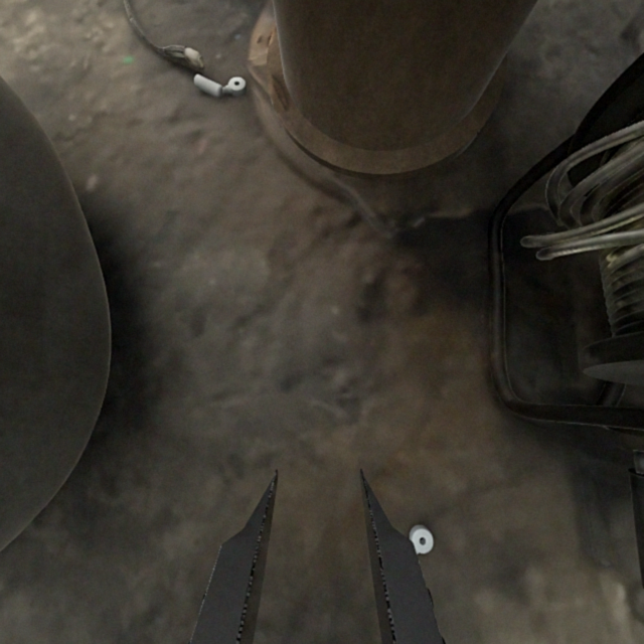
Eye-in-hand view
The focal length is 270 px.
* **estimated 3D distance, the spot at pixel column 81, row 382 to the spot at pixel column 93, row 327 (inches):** 2
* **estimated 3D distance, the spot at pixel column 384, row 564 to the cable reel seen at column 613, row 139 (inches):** 12
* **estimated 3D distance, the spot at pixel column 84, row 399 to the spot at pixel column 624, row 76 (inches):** 18
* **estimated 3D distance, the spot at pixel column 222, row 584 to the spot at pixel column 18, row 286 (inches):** 9
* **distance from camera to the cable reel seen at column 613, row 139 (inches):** 8
